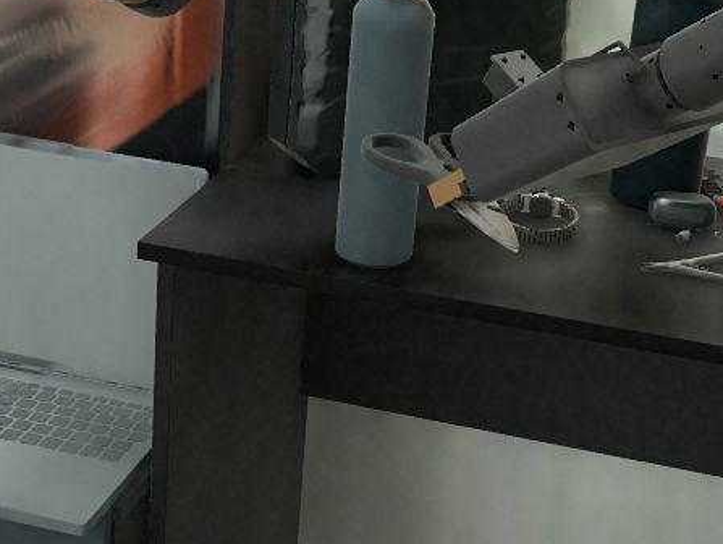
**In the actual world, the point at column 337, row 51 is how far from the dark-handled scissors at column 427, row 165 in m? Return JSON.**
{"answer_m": 0.43}

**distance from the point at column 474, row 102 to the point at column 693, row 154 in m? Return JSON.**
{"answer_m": 0.21}

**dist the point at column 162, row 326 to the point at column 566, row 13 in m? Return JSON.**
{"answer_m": 0.51}

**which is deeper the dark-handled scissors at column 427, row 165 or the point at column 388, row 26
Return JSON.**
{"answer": "point at column 388, row 26"}

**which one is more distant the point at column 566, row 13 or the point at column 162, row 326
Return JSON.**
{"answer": "point at column 566, row 13"}

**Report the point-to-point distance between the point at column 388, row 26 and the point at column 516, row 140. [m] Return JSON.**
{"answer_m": 0.38}

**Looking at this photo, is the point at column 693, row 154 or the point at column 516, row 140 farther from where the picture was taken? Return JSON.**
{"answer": "point at column 693, row 154"}

